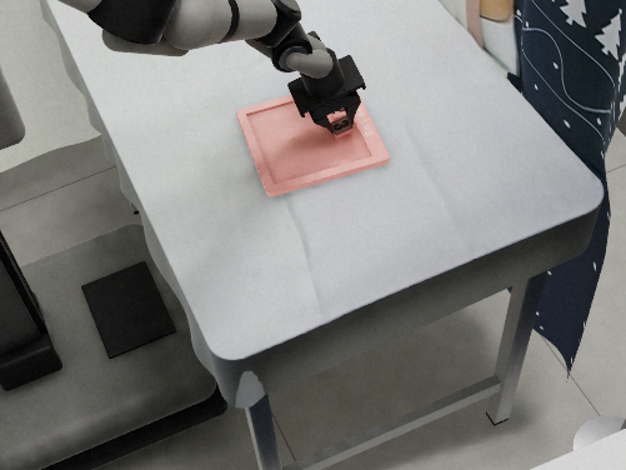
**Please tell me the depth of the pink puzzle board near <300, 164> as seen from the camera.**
Roughly 1.45 m.

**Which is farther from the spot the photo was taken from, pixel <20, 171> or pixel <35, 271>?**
Pixel <20, 171> is more distant.

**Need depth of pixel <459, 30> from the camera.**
Approximately 1.61 m.

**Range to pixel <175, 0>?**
1.02 m, roughly.

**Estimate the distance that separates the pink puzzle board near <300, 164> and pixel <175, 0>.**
Approximately 0.47 m.

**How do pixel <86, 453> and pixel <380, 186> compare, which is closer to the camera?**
I'd say pixel <380, 186>.

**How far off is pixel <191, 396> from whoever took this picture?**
About 1.87 m from the camera.

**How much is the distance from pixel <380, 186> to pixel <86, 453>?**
I get 0.87 m.

